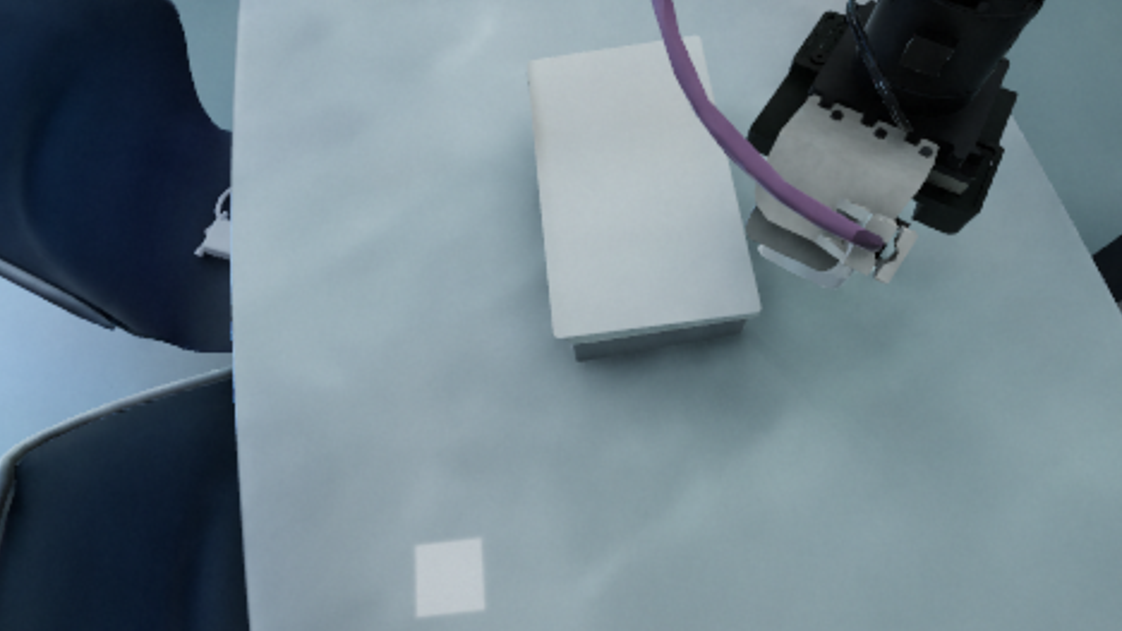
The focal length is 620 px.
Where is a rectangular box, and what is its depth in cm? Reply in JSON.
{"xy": [677, 205], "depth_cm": 45.0}
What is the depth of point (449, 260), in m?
0.536
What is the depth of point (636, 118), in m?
0.479
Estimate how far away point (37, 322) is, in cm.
142.8
